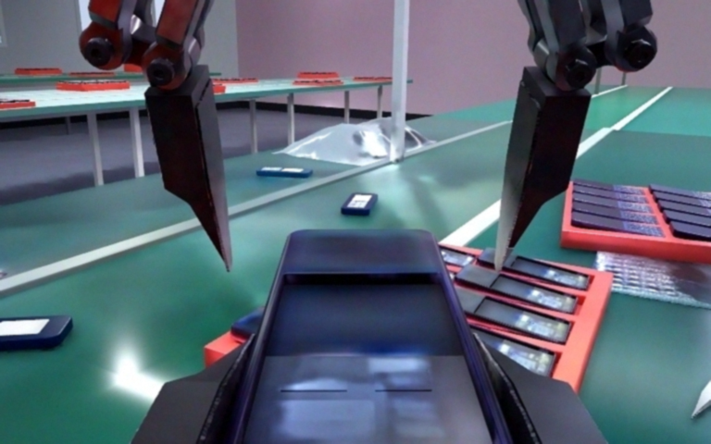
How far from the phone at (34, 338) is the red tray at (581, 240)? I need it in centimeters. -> 70.5 cm
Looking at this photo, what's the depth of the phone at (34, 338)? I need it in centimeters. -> 55.2 cm
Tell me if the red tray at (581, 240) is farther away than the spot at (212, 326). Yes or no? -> Yes
